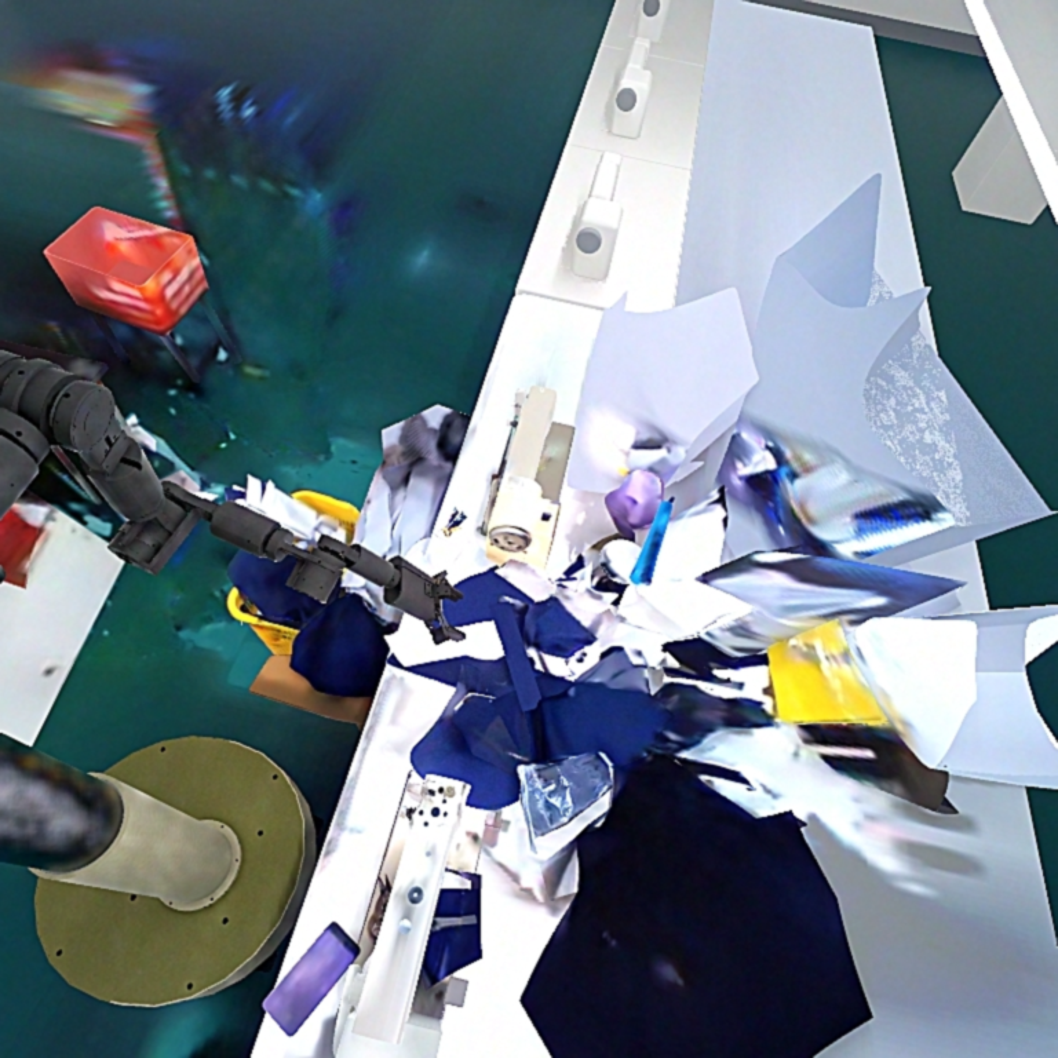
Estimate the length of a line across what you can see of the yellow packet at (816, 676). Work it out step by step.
True size ≈ 20.6 cm
Edges: (799, 633), (835, 722)
Size in pixels = sqrt((835 - 799)^2 + (722 - 633)^2) = 96 px
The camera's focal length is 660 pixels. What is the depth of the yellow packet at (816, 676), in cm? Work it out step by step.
Distance from the camera = focal length * true size / size in pixels = 660 * 20.6 / 96 = 141.6 cm
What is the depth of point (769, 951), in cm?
122.5
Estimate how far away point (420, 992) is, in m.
1.177
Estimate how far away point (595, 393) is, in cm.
191.5
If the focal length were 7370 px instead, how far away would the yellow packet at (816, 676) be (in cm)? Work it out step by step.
Distance from the camera = focal length * true size / size in pixels = 7370 * 20.6 / 96 = 1581.5 cm
